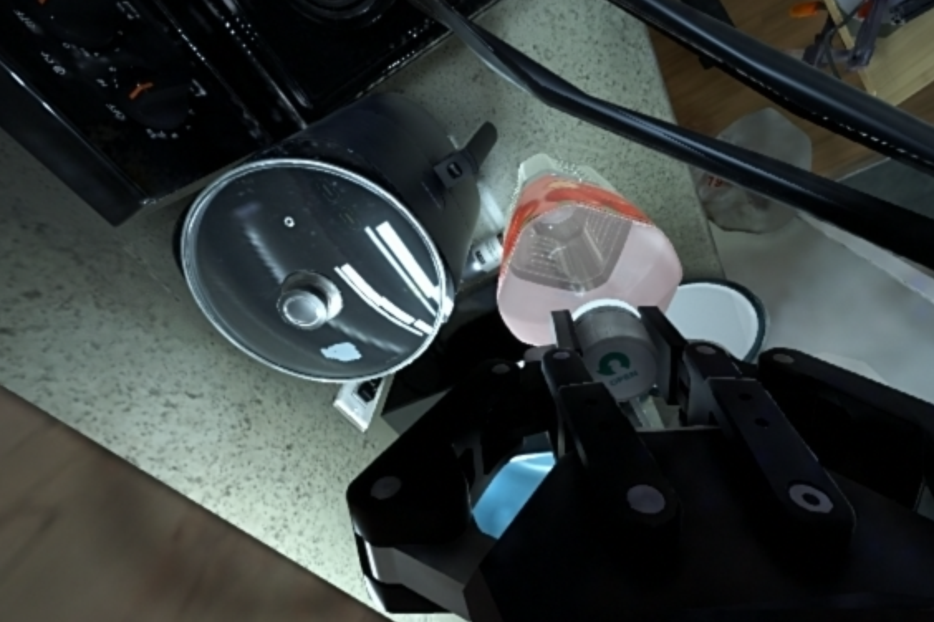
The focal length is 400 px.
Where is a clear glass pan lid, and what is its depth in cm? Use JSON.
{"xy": [363, 305], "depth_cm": 41.0}
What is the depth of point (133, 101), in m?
0.333
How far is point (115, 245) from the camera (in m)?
0.404
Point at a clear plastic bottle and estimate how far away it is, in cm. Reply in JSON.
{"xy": [595, 252], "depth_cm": 17.2}
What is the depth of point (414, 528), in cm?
7.3
